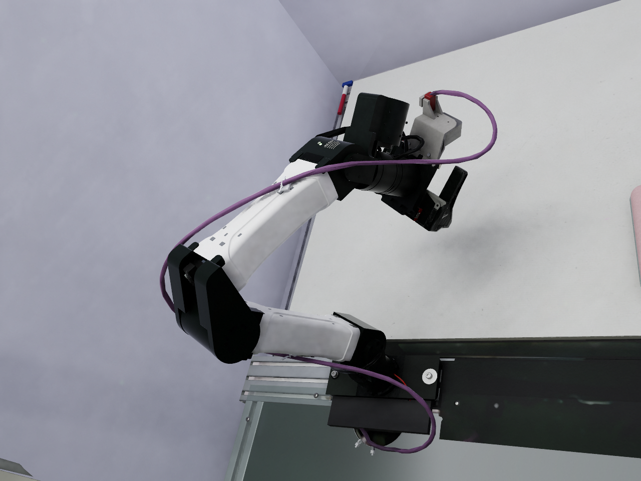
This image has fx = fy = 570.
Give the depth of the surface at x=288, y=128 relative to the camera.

130.9 centimetres.

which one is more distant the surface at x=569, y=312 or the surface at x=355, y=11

The surface at x=355, y=11 is the farther one.

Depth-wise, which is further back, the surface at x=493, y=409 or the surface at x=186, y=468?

The surface at x=186, y=468, I'd say.

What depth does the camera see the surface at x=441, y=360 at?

I'd estimate 92.1 centimetres.

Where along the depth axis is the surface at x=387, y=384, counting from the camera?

90.9 centimetres.

